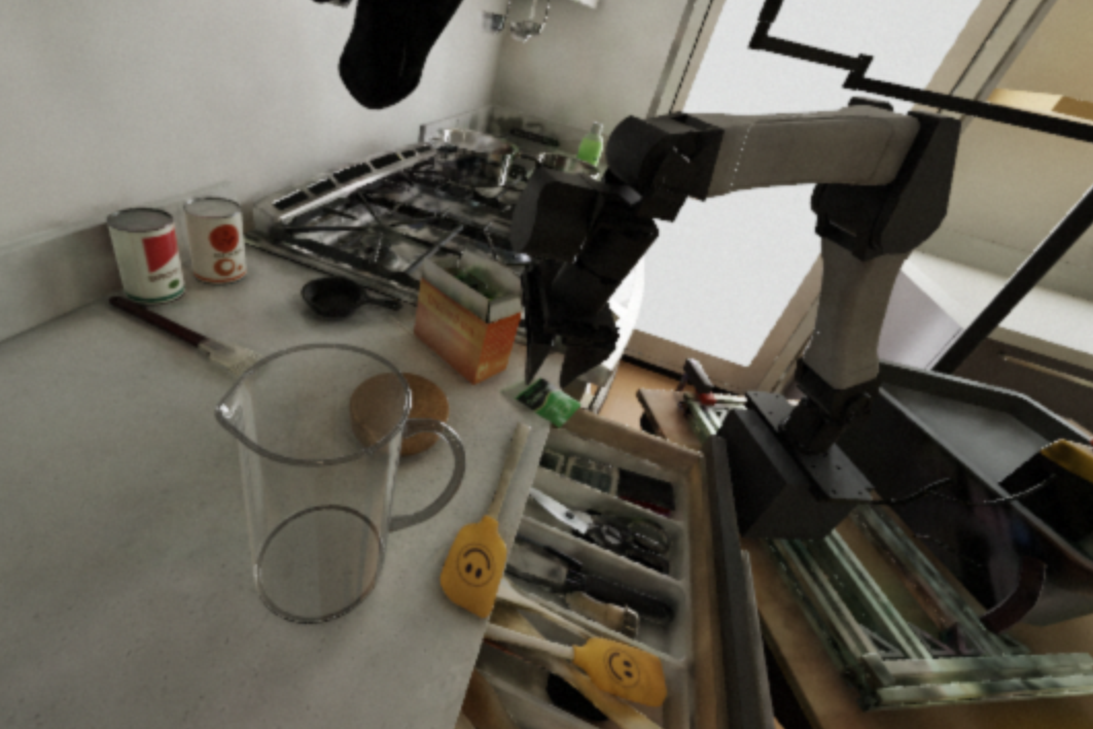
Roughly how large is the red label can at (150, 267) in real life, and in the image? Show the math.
Real span ≈ 13.2 cm
Edge pixels: (136, 208), (160, 304)
Span in the image = √((160 − 136)² + (304 − 208)²) = 99 px
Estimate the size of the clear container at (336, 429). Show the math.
Real span ≈ 15.4 cm
Edge pixels: (249, 541), (407, 383)
Span in the image = √((407 − 249)² + (541 − 383)²) = 223 px
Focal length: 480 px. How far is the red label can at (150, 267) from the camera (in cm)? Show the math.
Distance = focal length × real span ÷ span in the image = 480 × 13.2 ÷ 99 = 64.0 cm
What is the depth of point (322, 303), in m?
0.738
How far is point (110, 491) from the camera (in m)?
0.434
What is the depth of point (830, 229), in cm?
50.3
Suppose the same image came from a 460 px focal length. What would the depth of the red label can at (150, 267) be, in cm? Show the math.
Distance = focal length × real span ÷ span in the image = 460 × 13.2 ÷ 99 = 61.3 cm
